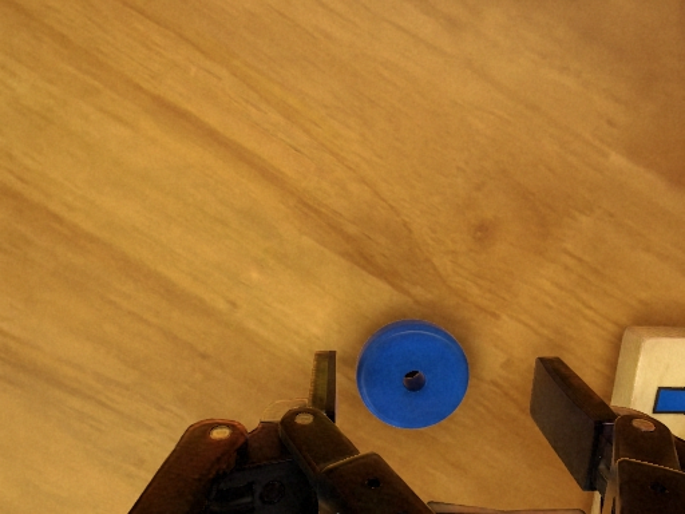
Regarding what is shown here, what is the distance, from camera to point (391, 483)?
87mm

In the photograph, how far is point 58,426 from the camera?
175 mm

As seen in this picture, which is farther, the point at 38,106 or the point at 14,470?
the point at 14,470

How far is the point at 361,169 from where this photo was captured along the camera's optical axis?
15.8 cm

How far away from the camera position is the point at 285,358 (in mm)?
172

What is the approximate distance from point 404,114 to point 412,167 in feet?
0.055

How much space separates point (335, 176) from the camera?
0.158 m

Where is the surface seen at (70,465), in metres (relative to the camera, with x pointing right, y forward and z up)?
(-0.099, 0.179, -0.076)

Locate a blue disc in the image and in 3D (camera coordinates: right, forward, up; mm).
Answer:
[444, 386], at (34, 165, -43)

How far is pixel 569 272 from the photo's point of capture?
0.168 m

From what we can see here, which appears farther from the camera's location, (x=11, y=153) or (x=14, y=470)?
(x=14, y=470)

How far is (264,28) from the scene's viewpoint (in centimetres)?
14.7

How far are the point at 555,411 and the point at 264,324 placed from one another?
0.095m

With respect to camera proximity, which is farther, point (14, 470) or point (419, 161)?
point (14, 470)

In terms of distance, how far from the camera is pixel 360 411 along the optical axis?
0.584ft

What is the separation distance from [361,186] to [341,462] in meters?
0.090

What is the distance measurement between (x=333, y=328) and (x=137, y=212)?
7.5cm

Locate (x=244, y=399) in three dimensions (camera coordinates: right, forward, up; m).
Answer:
(-0.035, 0.175, -0.051)
